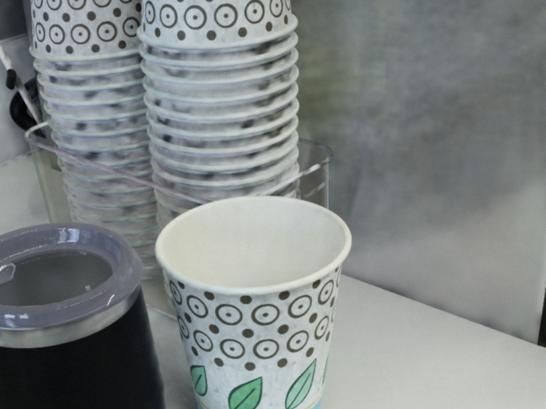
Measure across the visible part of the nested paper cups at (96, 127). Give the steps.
Real size ~ 2.0 cm
Opposite edges: (96, 108), (96, 139)
Apparent size = 139 - 108 = 31 px
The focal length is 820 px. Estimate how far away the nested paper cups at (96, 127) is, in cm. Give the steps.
Depth = focal length * real size / apparent size = 820 * 2.0 / 31 = 52.9 cm
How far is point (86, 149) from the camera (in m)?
0.520
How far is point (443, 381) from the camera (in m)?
0.454
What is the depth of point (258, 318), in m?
0.347
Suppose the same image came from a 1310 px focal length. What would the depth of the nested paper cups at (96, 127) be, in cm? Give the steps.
Depth = focal length * real size / apparent size = 1310 * 2.0 / 31 = 84.5 cm
